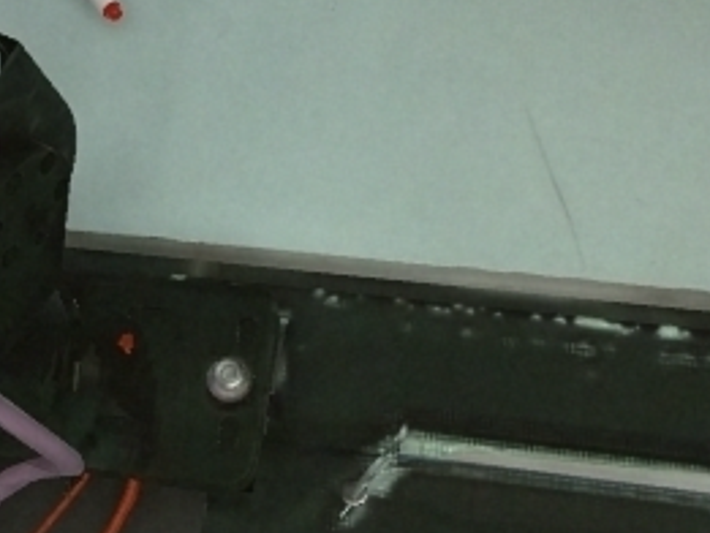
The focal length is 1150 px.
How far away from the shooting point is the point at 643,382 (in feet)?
1.352

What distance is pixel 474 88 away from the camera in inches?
18.69

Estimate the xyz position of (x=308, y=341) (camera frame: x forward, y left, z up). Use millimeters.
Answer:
(423, 17, -26)

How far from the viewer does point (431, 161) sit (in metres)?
0.460

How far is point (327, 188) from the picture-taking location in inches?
17.95

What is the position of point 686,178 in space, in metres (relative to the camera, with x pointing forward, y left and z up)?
(0.452, -0.127, 0.035)

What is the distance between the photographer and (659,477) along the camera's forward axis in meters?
0.397

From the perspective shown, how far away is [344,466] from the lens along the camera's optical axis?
1.315ft

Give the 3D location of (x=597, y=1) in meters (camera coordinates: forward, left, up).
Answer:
(0.492, -0.104, 0.114)

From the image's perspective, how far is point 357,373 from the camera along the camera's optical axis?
417 mm

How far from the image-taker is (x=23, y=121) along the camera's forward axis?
0.977 ft

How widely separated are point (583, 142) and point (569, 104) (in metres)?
0.019

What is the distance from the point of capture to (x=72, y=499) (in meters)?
0.394
